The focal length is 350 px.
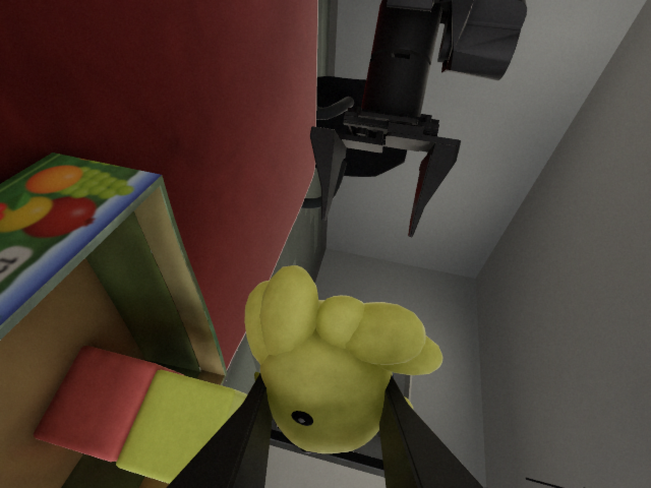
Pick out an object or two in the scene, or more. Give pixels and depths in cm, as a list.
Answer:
- pale yellow toy animal [305,338]: 12.7 cm
- pink block [99,412]: 23.4 cm

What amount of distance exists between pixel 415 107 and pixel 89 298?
0.31 metres

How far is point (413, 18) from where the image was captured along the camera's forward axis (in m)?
0.30

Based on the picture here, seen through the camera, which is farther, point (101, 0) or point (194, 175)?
point (194, 175)

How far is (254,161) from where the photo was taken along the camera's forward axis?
0.53 m

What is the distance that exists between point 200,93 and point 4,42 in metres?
0.19

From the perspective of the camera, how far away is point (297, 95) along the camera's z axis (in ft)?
2.24

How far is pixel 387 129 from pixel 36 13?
23.7 cm

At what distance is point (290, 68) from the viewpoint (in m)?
0.61

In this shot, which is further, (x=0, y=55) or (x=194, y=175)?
(x=194, y=175)

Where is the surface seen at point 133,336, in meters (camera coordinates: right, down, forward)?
(-0.171, 0.082, 0.312)

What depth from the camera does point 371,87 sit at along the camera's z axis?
1.044 ft

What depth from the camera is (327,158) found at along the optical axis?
0.30 m

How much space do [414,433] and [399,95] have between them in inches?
10.83

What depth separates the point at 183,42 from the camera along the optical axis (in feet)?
1.02

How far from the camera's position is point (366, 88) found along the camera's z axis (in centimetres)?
32.6

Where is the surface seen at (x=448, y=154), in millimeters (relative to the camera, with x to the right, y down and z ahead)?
(100, -73, 285)
